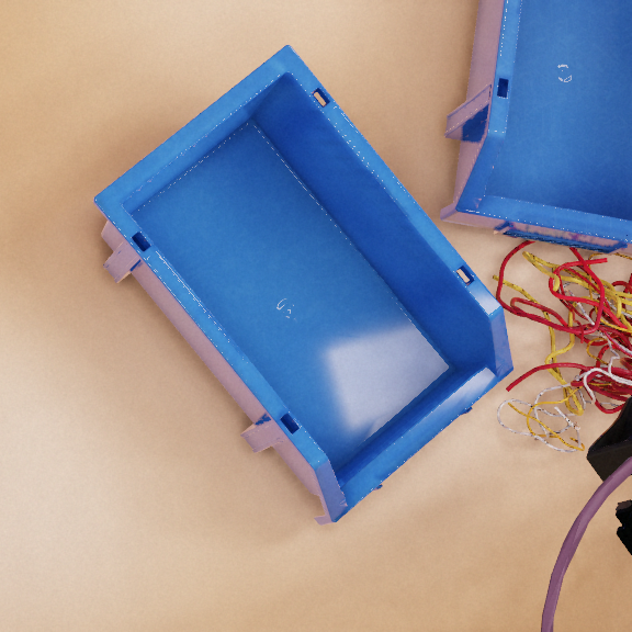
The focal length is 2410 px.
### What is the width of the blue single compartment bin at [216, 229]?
17 cm

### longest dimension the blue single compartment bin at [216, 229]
25 cm

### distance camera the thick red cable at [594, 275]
152 cm

